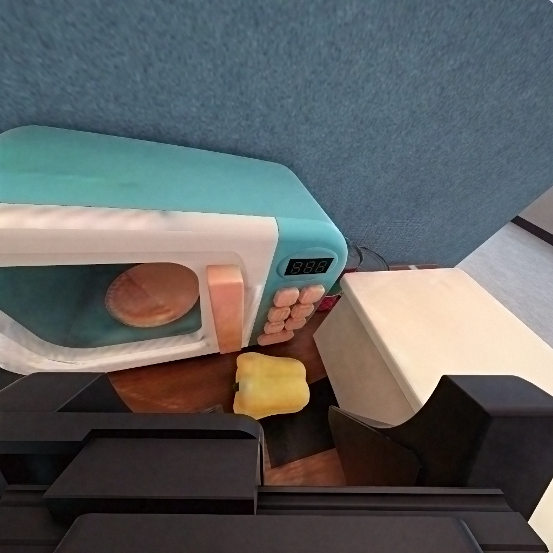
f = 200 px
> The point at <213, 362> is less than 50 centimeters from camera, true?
yep
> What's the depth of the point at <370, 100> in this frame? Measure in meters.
0.166 meters from the camera.
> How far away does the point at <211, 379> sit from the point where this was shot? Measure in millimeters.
181 millimeters, roughly.
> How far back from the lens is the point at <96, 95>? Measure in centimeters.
About 12.6 centimeters.
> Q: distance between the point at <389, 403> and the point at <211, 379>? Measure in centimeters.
Looks like 14.3 centimeters.
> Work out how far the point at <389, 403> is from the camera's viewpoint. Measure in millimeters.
It's 132 millimeters away.
